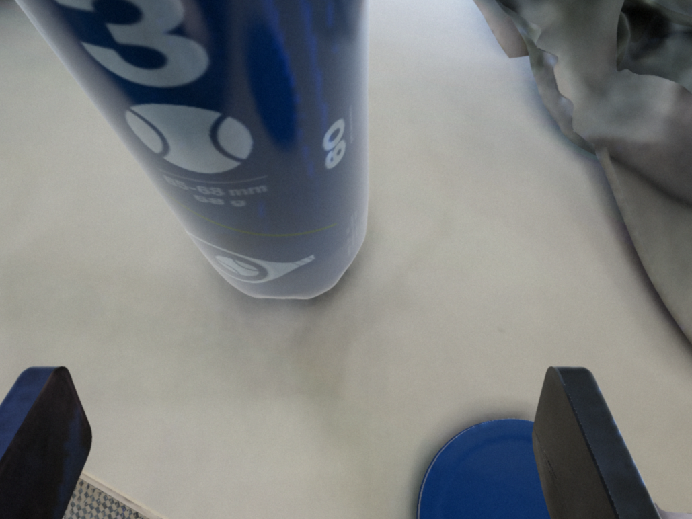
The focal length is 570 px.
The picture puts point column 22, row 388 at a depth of 95 millimetres.
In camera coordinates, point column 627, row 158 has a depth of 261 millimetres.
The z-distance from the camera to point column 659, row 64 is 282 millimetres.
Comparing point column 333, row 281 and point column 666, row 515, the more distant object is point column 333, row 281.
